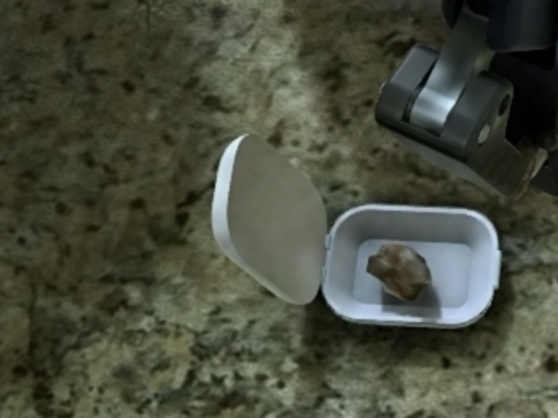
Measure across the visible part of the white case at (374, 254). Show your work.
Actual size ≈ 10.3 cm
Edges: (213, 198), (493, 295)
Apparent size = √((493 − 213)² + (295 − 198)²) = 296 px
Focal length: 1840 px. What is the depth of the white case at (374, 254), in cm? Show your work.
Distance = focal length × actual size ÷ apparent size = 1840 × 10.3 ÷ 296 = 64.0 cm
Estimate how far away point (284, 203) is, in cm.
61.8
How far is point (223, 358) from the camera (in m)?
0.641
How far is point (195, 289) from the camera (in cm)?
65.2
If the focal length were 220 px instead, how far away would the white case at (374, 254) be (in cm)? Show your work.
Distance = focal length × actual size ÷ apparent size = 220 × 10.3 ÷ 296 = 7.7 cm
